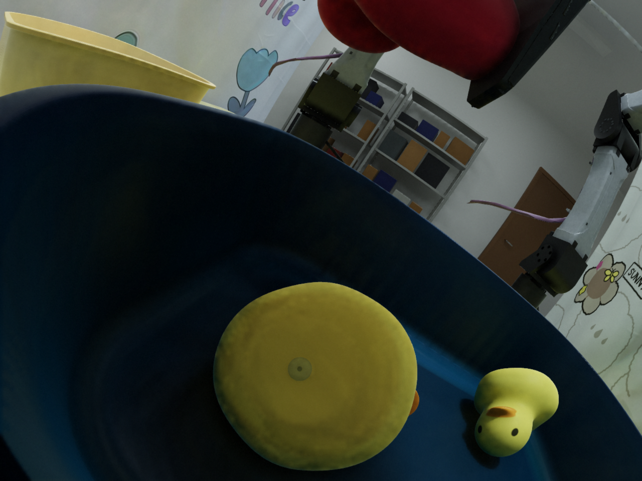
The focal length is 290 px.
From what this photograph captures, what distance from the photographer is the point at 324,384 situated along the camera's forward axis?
5.0 centimetres

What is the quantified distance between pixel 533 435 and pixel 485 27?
0.211 metres

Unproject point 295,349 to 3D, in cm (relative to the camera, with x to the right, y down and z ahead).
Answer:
(-0.5, 2.2, 5.5)

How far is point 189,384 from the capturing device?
2.45 inches

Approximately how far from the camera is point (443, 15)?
3.5 cm

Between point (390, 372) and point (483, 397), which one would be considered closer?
point (390, 372)

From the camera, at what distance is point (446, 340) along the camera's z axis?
0.148 meters

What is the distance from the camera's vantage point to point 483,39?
0.124 ft

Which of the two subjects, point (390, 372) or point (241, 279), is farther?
point (241, 279)

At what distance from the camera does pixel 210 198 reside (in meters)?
0.084

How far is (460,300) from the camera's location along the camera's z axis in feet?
0.472

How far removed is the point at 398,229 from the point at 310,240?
4.7 cm

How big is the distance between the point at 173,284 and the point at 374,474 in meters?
0.087

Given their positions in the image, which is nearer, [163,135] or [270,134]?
[163,135]

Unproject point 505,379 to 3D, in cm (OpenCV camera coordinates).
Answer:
(8.3, 6.2, 9.9)

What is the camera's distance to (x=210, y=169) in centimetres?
7.6

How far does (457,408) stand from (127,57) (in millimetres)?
232
